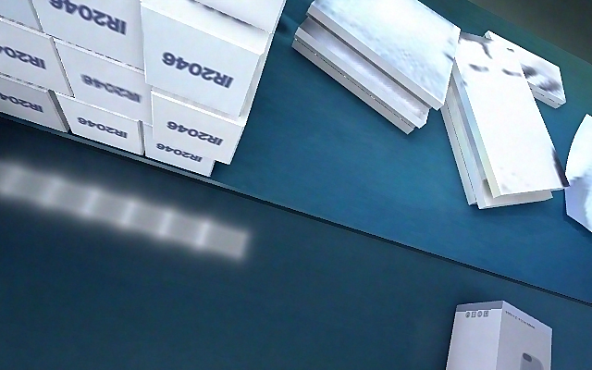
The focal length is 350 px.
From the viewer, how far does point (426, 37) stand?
33.4 centimetres

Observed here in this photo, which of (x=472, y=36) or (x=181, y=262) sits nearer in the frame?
(x=181, y=262)

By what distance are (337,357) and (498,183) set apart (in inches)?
7.99

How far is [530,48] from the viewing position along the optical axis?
0.49m

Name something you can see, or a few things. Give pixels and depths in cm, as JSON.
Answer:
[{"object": "tall stack carton", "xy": [187, 133], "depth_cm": 19.4}]

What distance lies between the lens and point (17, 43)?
0.17 meters

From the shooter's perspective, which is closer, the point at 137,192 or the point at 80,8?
the point at 80,8

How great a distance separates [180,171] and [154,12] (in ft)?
0.47

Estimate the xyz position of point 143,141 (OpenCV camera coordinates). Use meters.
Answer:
(-0.104, -0.030, 0.239)

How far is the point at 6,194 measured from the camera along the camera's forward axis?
0.728ft

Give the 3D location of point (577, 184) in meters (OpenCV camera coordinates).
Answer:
(0.318, -0.001, 0.395)

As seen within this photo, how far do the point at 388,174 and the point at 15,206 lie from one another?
28.1 centimetres

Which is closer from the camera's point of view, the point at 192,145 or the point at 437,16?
the point at 192,145

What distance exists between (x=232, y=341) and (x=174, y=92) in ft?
0.54

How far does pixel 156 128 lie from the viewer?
0.638 feet

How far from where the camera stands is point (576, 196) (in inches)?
15.16

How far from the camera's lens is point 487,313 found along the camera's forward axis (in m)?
0.27

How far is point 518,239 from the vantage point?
0.35m
